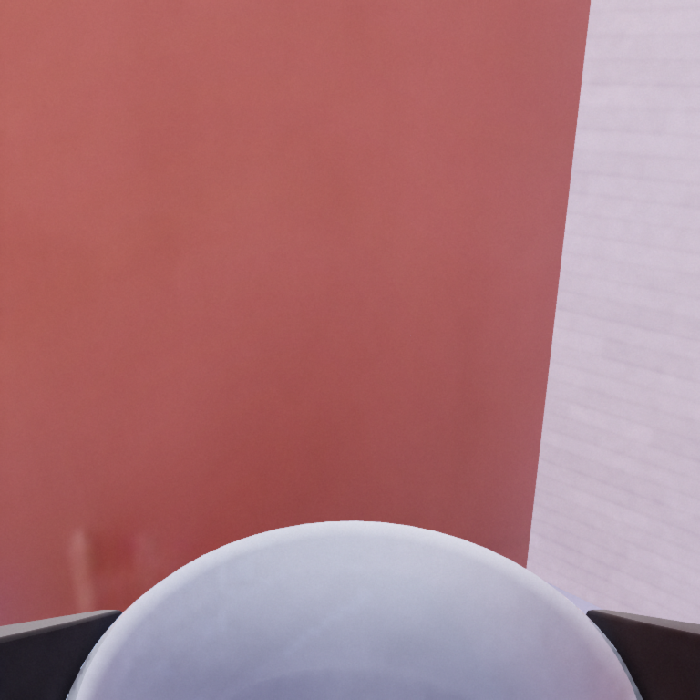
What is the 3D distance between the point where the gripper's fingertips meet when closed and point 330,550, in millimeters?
14

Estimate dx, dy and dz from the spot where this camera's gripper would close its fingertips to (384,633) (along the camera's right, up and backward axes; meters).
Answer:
(0.004, -0.001, -0.012)

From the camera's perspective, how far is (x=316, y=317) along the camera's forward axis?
0.852 m

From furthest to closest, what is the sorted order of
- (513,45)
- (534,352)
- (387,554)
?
(534,352) → (513,45) → (387,554)

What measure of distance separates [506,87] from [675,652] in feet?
3.515

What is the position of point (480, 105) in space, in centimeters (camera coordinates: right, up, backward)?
(18.1, 33.8, -100.1)

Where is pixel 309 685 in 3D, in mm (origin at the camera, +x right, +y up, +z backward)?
(-6, -52, -112)

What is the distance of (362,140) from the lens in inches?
32.88

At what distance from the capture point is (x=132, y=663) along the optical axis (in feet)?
0.266

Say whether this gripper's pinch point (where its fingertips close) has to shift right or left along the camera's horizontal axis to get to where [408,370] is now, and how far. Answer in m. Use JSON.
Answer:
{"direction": "right", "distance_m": 0.083}

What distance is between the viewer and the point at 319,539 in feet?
0.319

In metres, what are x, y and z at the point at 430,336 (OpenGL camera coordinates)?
(0.117, 0.019, -1.052)

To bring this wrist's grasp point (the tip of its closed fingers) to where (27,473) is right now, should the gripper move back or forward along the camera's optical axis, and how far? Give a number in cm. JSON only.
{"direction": "forward", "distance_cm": 52.8}

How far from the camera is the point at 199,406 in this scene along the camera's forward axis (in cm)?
74.8

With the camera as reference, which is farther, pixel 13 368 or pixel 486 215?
pixel 486 215

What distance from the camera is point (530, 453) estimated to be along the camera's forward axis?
144.1 cm

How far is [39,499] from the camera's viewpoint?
0.634 meters

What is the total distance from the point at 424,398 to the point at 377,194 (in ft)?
1.114

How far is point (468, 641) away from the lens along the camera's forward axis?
98 millimetres

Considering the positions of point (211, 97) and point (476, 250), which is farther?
point (476, 250)

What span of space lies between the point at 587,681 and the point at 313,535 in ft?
0.123

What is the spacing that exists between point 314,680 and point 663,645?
0.060m

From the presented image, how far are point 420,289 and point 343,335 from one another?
163 mm

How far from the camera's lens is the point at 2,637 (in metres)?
0.061

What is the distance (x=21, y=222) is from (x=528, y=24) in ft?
2.598

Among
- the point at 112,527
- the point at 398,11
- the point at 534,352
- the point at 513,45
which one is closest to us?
the point at 112,527

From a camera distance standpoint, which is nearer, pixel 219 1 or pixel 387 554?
pixel 387 554
